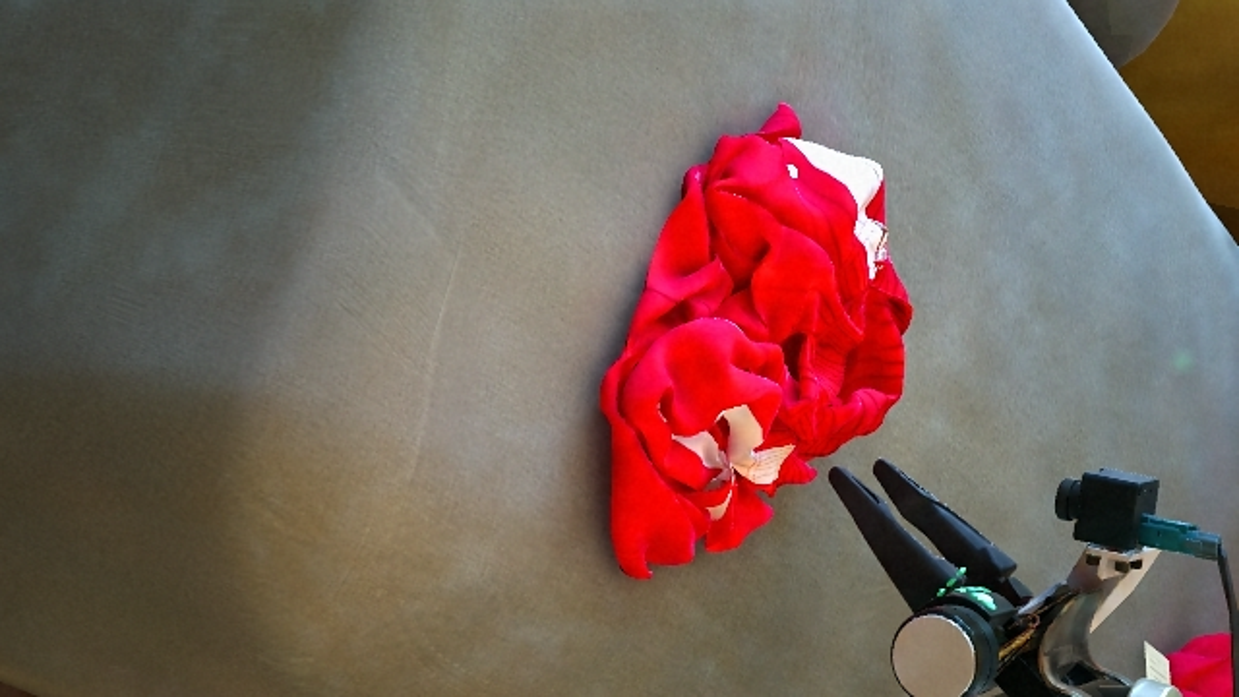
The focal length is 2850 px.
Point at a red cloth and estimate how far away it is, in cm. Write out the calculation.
Location: (732, 287)
Endpoints: (683, 563), (844, 155)
Size in the image = √((844 - 683)² + (563 - 155)²) = 439 px
Physical size ≈ 19.9 cm
Depth = focal length · physical size / size in the image = 2850 · 19.9 / 439 = 129.2 cm
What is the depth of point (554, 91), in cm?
117.9
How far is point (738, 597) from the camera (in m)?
1.32
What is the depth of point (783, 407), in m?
1.24
